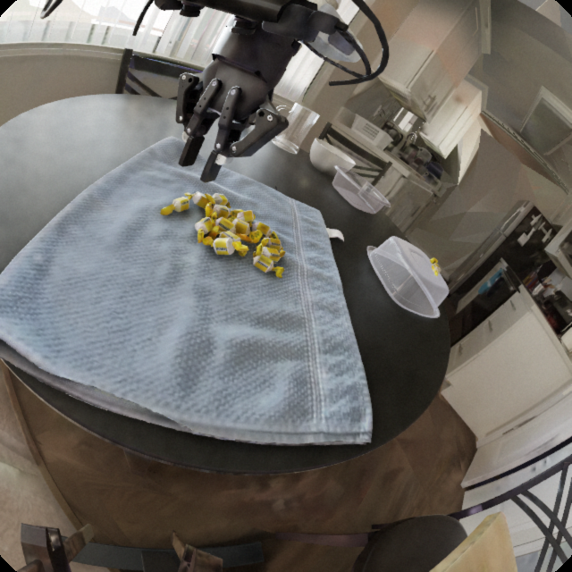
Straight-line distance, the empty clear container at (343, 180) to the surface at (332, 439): 65.8cm.
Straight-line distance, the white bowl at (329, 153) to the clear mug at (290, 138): 14.1cm.
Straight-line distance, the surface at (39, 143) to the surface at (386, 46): 46.4cm.
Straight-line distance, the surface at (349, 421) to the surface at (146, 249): 23.4cm.
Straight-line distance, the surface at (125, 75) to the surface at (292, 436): 101.4cm.
